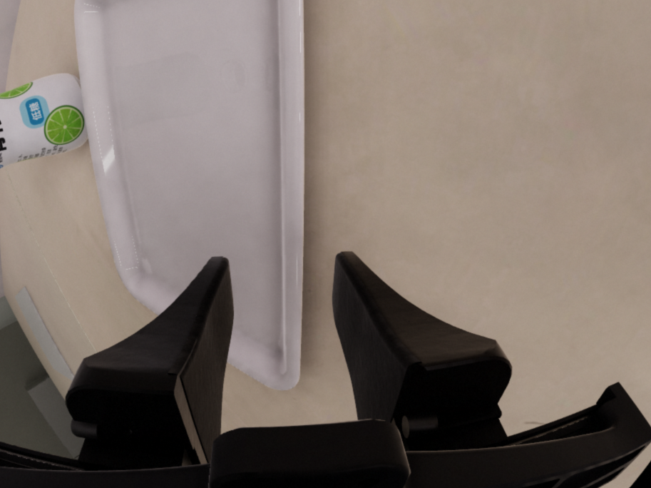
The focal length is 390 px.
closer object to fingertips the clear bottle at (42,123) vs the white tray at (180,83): The white tray.
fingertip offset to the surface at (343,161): 3 cm right, 3 cm up and 5 cm forward.
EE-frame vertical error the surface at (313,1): 9 cm up.
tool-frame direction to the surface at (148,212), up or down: Down.
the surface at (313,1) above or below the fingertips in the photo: Above.
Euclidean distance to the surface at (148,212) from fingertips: 17 cm.
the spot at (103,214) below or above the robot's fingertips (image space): Above.
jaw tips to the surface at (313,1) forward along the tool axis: 5 cm.
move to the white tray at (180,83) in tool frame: 5 cm left, 5 cm up and 11 cm forward.
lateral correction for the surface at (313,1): Right.
